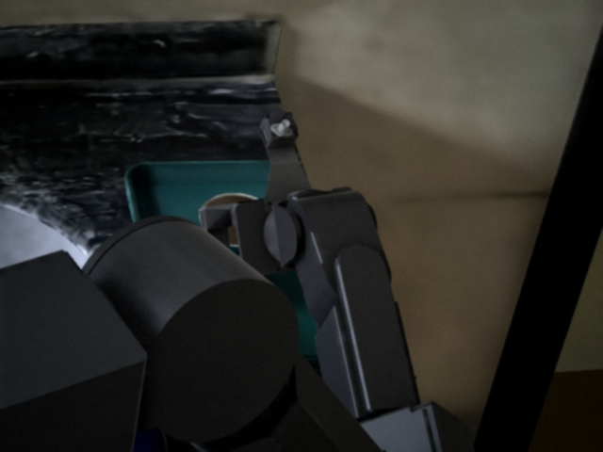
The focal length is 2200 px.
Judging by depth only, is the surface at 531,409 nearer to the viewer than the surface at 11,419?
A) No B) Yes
A
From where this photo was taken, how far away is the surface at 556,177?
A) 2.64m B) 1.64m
A
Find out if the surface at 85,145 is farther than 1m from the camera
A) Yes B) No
A
